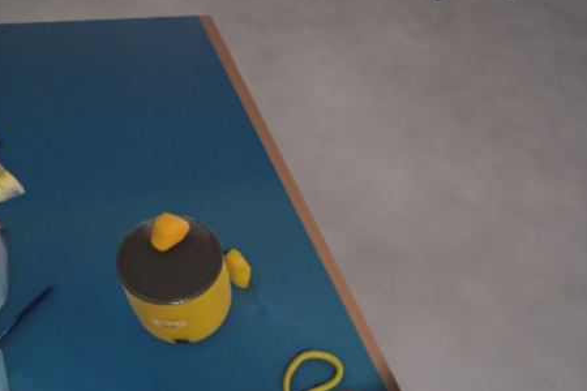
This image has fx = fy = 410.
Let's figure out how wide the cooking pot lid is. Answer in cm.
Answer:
12.6 cm
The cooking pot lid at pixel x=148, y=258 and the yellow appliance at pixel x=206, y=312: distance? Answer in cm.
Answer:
10.7 cm
